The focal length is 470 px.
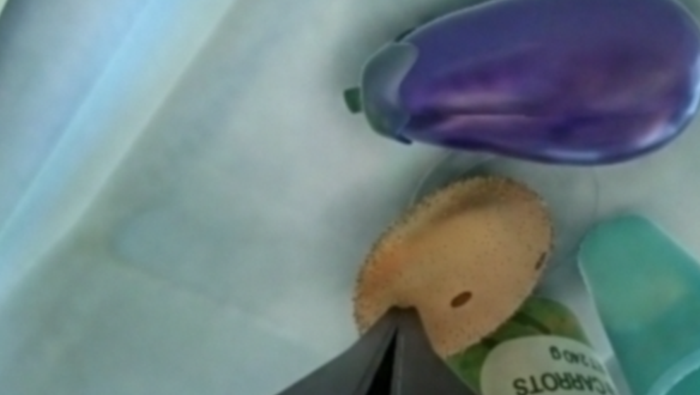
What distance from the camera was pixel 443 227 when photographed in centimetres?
11.3

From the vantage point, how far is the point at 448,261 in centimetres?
11.2

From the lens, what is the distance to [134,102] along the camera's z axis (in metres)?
0.086

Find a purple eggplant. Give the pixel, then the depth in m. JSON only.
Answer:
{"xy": [597, 86], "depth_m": 0.077}

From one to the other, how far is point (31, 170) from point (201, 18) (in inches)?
1.33

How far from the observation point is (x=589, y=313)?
171mm

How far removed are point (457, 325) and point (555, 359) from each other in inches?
1.65

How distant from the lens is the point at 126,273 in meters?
0.151

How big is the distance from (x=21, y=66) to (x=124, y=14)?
12mm

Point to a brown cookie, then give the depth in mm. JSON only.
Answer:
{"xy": [472, 255], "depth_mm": 112}

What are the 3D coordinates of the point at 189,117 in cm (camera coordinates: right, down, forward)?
(-3.7, -2.0, 12.1)

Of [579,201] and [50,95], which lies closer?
[50,95]

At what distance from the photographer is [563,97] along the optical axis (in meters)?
0.079

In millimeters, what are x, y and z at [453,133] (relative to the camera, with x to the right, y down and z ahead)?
(22, -13, 93)

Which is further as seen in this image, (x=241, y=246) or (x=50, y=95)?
(x=241, y=246)

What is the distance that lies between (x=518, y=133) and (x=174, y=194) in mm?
94

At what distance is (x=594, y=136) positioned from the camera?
8.2 centimetres

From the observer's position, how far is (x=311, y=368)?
0.168m
